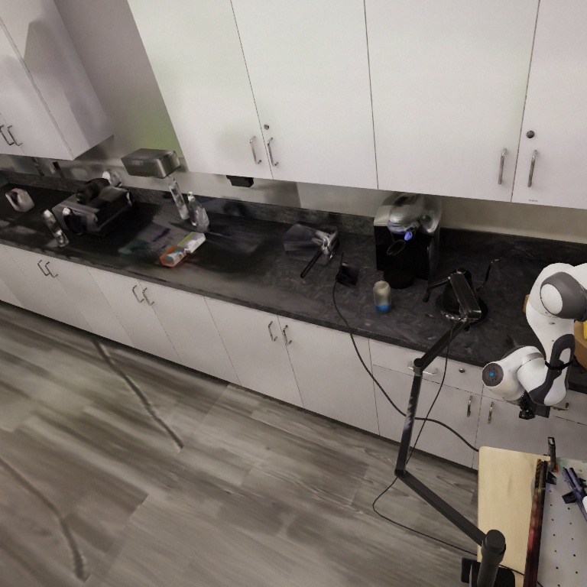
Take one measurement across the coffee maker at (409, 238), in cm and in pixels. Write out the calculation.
Real span: about 26.2 cm
Opposite edges: (374, 236), (439, 240)
Apparent span = sqrt((439 - 374)^2 + (240 - 236)^2) = 65 px
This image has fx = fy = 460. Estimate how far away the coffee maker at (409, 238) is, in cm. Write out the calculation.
Distance = focal length * real span / apparent span = 460 * 26.2 / 65 = 185.4 cm
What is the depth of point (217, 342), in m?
2.494
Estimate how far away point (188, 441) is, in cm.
259.9
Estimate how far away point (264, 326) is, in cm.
216.0
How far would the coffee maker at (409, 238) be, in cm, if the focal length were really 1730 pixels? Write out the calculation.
Distance = focal length * real span / apparent span = 1730 * 26.2 / 65 = 697.3 cm
